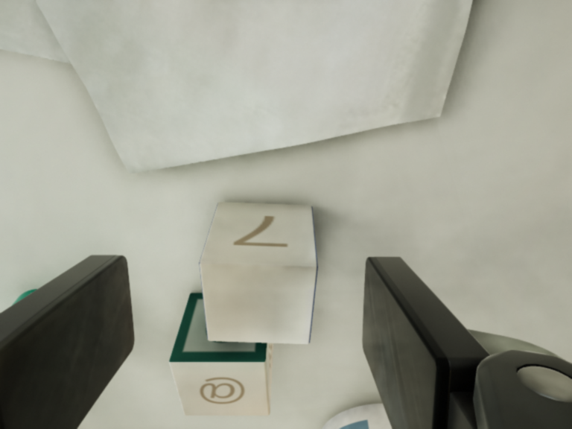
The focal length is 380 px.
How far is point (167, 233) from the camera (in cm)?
12.8
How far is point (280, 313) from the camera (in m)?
0.105
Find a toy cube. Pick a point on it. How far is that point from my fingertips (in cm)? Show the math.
Where the fingertips would meet: pixel (250, 294), depth ≈ 8.4 cm
Toy cube: pixel (242, 244), depth ≈ 10.2 cm
Ahead = object depth - fingertip depth = 10.2 - 8.4 = 1.8 cm
Right of the fingertips ≈ -0.4 cm
Down from the fingertips ≈ -0.9 cm
Distance = √(ahead² + right² + down²) = √(1.8² + (-0.4)² + (-0.9)²) = 2.1 cm
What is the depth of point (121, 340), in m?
0.076
